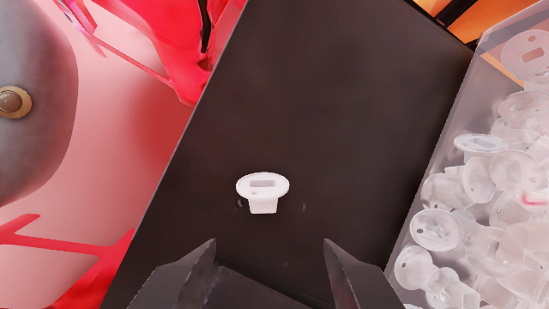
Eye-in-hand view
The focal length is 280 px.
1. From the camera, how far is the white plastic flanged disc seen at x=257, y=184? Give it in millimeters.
187 mm.
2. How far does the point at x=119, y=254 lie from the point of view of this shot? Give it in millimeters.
686 mm.
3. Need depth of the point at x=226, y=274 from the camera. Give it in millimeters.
182 mm.
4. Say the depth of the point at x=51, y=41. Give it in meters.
0.624 m.
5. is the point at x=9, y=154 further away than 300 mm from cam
Yep.
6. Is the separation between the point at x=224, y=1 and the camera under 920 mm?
Yep.
